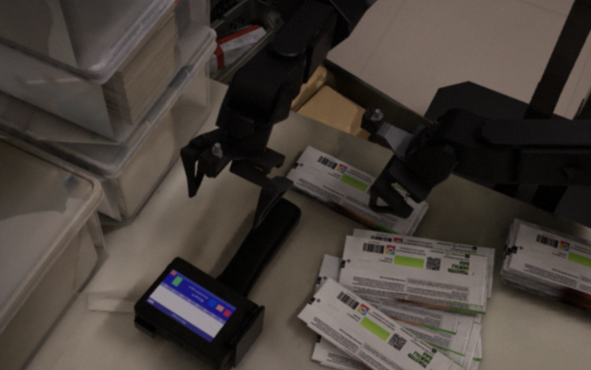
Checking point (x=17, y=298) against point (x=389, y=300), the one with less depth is point (x=17, y=298).
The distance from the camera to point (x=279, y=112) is 102.1 centimetres.
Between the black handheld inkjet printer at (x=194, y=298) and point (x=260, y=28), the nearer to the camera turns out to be the black handheld inkjet printer at (x=194, y=298).
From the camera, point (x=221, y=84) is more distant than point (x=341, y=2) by 23.7 centimetres.
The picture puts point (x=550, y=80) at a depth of 153.8 centimetres.
